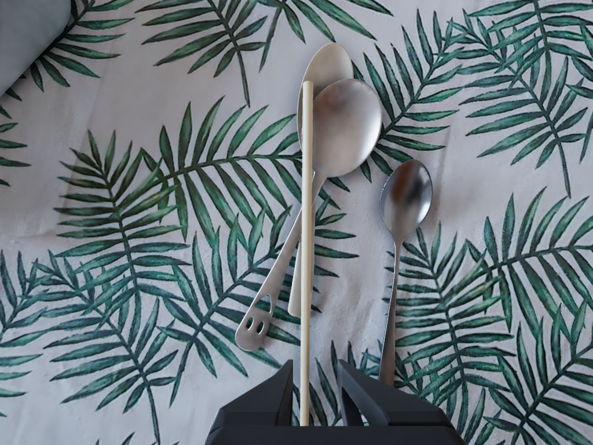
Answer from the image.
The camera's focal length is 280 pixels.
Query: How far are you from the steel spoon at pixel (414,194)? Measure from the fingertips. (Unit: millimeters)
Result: approximately 118 mm
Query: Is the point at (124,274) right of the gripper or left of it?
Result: left
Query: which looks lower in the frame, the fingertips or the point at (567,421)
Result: the point at (567,421)
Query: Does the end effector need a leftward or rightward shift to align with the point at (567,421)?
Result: right
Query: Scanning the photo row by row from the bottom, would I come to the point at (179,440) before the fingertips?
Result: yes
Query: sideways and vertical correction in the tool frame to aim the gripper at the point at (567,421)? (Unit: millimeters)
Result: 162 mm right, then 47 mm down
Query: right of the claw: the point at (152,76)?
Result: no
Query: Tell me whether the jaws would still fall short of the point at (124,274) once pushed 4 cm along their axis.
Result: no
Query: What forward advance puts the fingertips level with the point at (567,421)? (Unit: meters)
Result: approximately 0.017 m
